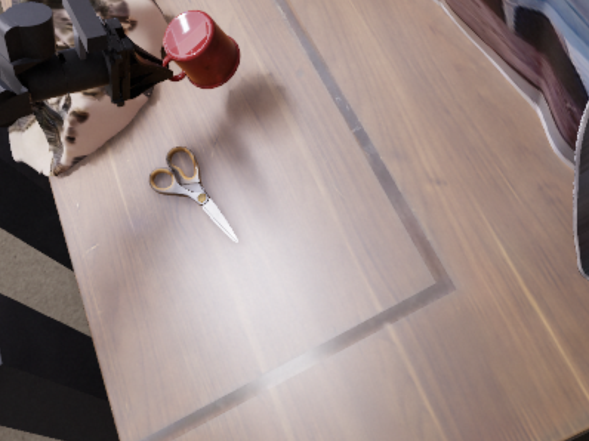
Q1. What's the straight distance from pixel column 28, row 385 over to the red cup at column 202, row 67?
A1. Somewhere around 58.1 cm.

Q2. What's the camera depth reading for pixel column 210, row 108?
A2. Approximately 117.9 cm.

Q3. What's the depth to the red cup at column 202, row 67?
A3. It's roughly 104.8 cm from the lens.

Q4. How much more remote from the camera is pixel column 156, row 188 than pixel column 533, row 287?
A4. 22.4 cm, approximately.

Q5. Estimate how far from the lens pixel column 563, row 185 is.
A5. 95.0 cm from the camera.

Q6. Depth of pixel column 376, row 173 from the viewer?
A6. Around 104.1 cm.

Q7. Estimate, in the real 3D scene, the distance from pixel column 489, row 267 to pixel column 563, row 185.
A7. Roughly 14.5 cm.

